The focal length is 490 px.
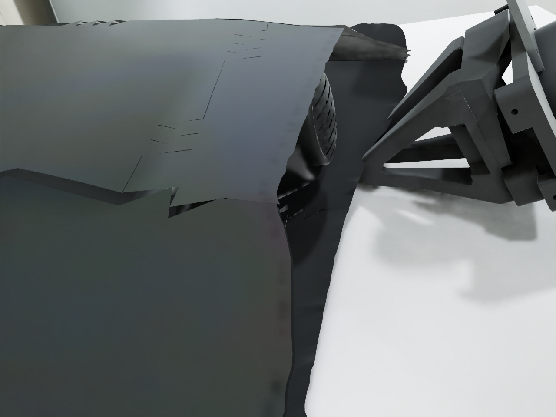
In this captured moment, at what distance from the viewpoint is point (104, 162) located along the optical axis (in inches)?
5.08

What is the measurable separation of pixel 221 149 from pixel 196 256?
3.6 cm

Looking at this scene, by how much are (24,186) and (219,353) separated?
6.7 centimetres

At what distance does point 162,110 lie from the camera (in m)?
0.151

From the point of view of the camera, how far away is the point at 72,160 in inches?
5.14

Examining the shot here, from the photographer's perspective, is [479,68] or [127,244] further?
[479,68]

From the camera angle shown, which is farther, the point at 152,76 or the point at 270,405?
the point at 152,76

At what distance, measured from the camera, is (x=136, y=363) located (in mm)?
102

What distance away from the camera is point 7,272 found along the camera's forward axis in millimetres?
115

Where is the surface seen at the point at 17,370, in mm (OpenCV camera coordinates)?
(-55, 34, 105)

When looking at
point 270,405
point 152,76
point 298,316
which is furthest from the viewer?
point 298,316

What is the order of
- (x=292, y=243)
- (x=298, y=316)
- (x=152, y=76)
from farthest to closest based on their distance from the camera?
(x=292, y=243) → (x=298, y=316) → (x=152, y=76)

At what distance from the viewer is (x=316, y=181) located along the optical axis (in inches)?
10.95

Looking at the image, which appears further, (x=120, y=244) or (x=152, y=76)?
(x=152, y=76)

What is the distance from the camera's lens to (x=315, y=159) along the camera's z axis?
228mm

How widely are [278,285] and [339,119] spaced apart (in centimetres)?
20.3

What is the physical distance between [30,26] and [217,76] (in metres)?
0.128

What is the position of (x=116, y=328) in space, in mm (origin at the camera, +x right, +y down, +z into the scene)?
(-35, 26, 106)

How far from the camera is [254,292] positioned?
0.343 ft

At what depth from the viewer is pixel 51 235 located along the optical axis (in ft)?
0.384

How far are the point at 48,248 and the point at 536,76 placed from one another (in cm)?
19.3

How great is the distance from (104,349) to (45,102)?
0.315 feet

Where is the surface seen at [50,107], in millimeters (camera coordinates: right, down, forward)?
(-73, -32, 159)
